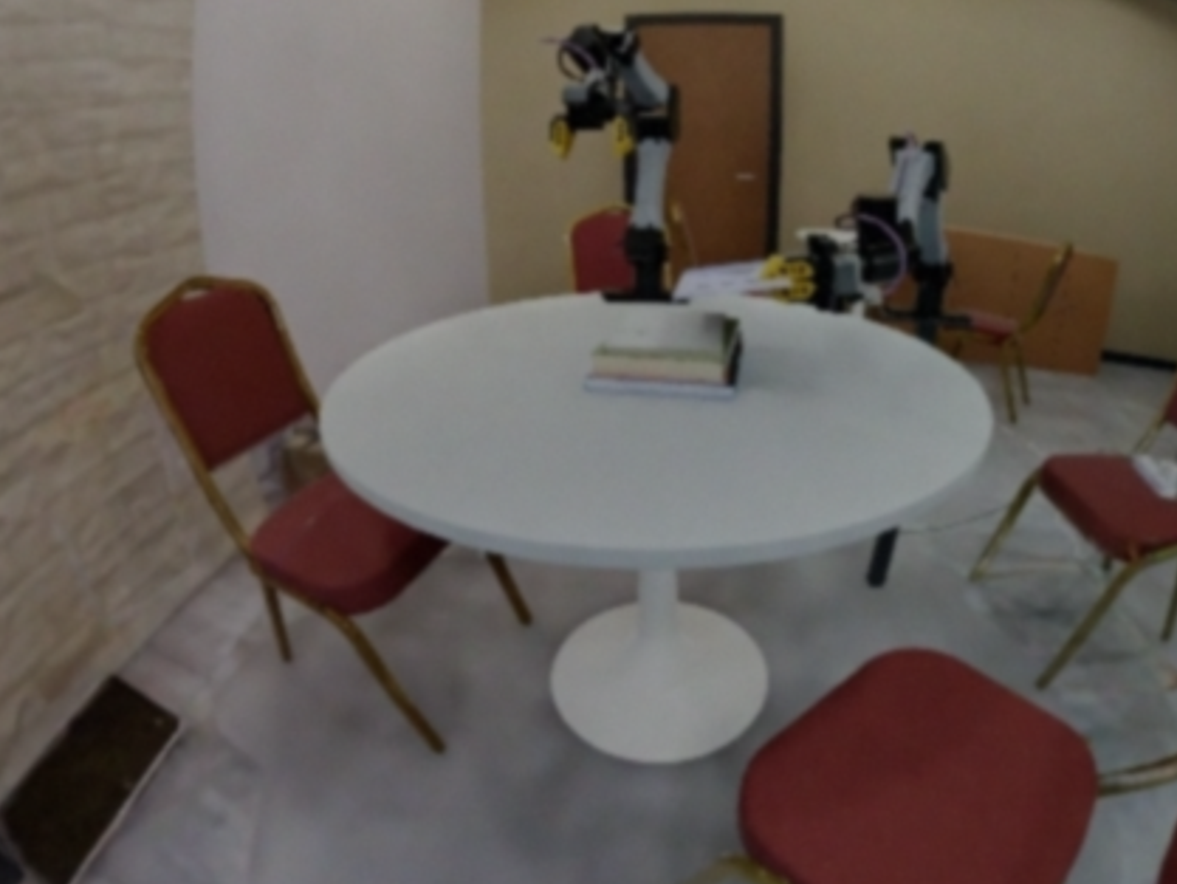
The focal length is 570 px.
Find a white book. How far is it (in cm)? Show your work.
Location: (664, 329)
Edge pixels: (616, 333), (722, 333)
Size in the image = 722 − 616 = 106 px
Actual size ≈ 14.7 cm
Distance = focal length × actual size / size in the image = 570 × 14.7 / 106 = 79.0 cm
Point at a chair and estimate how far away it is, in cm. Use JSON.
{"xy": [340, 571], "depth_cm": 82.8}
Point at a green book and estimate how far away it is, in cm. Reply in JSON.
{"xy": [715, 368], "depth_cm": 68.7}
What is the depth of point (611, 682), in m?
1.120
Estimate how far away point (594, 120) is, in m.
0.864
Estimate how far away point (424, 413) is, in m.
0.648
